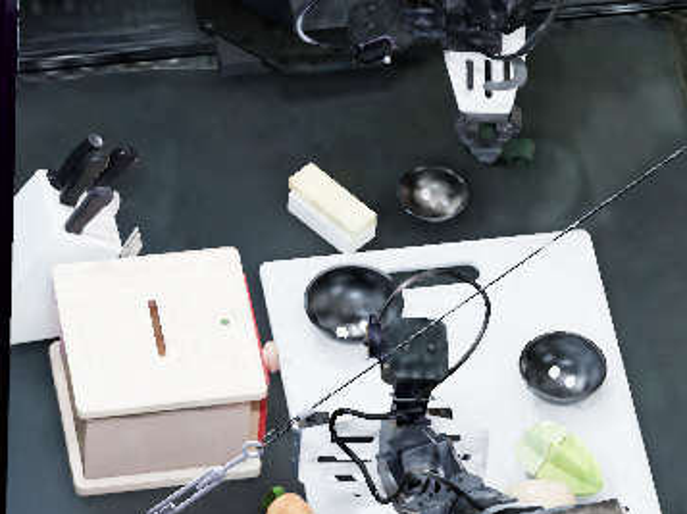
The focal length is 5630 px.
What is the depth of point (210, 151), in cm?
466.8
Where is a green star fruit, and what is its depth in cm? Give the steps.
Location: (576, 461)
Opposite edges: (521, 438), (604, 479)
Span in the image = √((604 - 521)² + (479 - 438)²) = 93 px
Physical span ≈ 7.4 cm
Distance = focal length × physical span / span in the image = 5630 × 7.4 / 93 = 448.0 cm
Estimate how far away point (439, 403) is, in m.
4.510
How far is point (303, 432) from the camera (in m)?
4.229
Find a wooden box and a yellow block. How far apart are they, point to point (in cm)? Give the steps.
Wooden box: pixel (137, 341), depth ≈ 439.9 cm
Yellow block: pixel (345, 226), depth ≈ 458.6 cm
Gap across the image ≈ 18.8 cm
Depth gap = 458.6 - 439.9 = 18.7 cm
Total distance = √(gap across the image² + depth gap²) = √(18.8² + 18.7²) = 26.5 cm
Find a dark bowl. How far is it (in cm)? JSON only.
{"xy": [568, 380], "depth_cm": 452.7}
